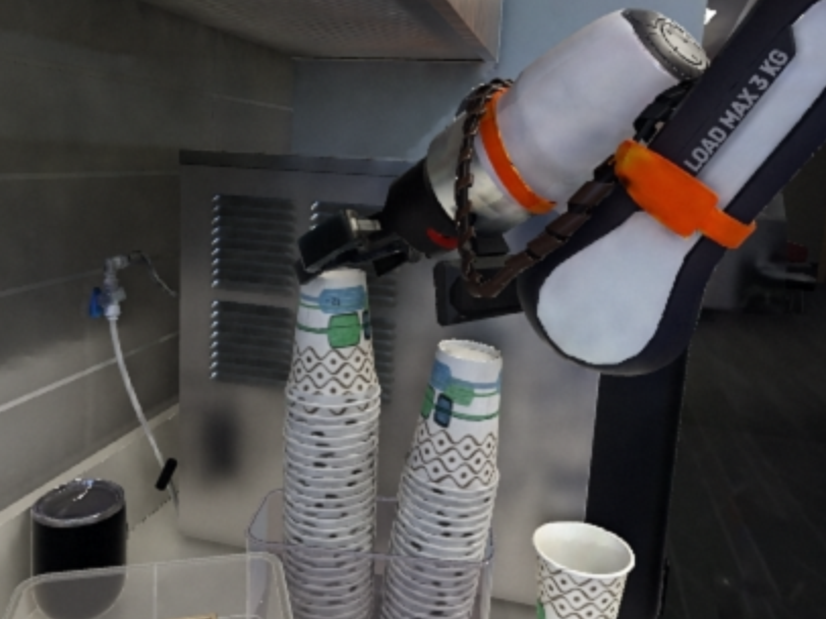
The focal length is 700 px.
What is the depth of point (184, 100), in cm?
88.2
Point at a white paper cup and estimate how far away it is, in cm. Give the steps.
Position in the image: (580, 579)
Edge pixels: (537, 594), (622, 594)
Apparent size = 622 - 537 = 85 px
Real size ≈ 7.2 cm
Distance from the camera = focal length × real size / apparent size = 700 × 7.2 / 85 = 59.3 cm
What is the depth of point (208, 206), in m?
0.748
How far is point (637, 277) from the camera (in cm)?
34.9
